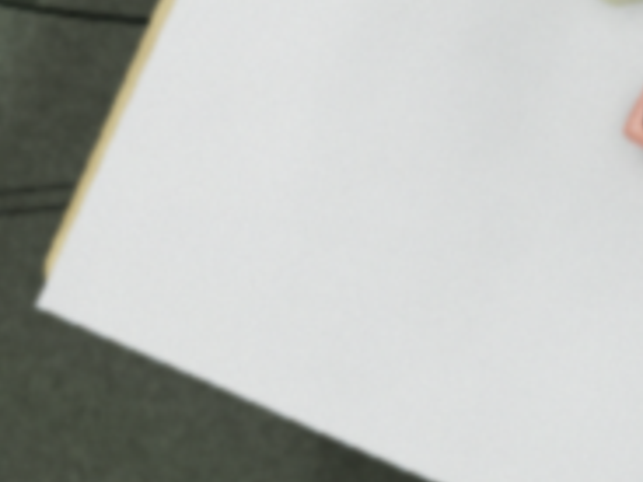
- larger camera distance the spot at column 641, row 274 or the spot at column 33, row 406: the spot at column 33, row 406
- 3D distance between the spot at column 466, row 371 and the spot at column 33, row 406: 34.9 inches
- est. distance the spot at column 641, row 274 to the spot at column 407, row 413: 8.0 inches
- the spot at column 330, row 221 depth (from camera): 39.1 inches
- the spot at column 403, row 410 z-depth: 38.1 inches
